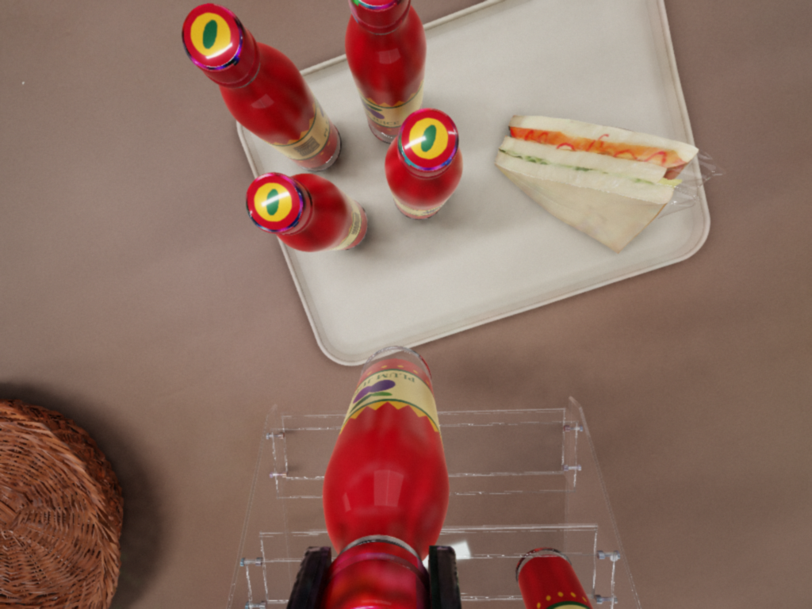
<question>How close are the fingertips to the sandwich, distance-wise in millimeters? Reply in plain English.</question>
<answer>The sandwich sits 272 millimeters from the gripper's fingertips.</answer>
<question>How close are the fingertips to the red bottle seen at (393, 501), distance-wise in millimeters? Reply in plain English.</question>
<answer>The red bottle seen at (393, 501) sits 19 millimeters from the gripper's fingertips.</answer>
